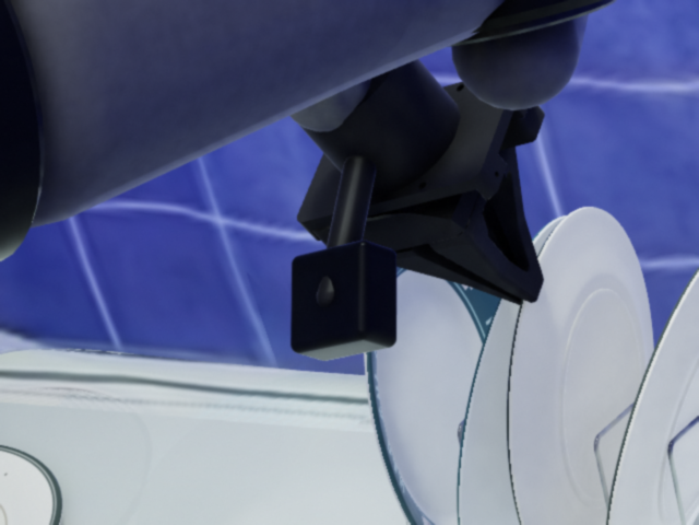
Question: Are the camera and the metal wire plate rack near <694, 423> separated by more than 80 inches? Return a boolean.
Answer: False

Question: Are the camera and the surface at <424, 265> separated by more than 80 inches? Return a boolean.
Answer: False

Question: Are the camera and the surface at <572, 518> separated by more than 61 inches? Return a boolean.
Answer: False

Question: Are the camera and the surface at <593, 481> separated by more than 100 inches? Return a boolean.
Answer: False

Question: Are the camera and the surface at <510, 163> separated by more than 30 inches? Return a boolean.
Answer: True

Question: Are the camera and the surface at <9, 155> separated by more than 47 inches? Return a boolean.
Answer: False

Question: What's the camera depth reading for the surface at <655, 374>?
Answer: Roughly 43.8 inches

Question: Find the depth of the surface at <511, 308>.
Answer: Roughly 45.7 inches

